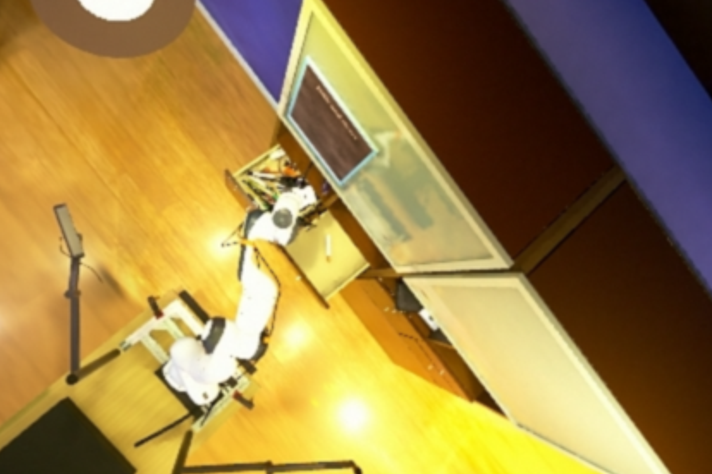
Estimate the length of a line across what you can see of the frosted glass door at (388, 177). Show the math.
Physical size ≈ 69.6 cm
Opposite edges: (292, 47), (455, 269)
Size in pixels = √((455 − 292)² + (269 − 47)²) = 275 px
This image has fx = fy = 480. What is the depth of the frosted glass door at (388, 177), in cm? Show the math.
Depth = focal length × physical size / size in pixels = 480 × 69.6 / 275 = 121.5 cm
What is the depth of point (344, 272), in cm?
212.2
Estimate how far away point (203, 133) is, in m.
2.96
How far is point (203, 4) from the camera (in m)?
2.95
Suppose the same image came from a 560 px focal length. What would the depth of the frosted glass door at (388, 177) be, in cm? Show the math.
Depth = focal length × physical size / size in pixels = 560 × 69.6 / 275 = 141.7 cm
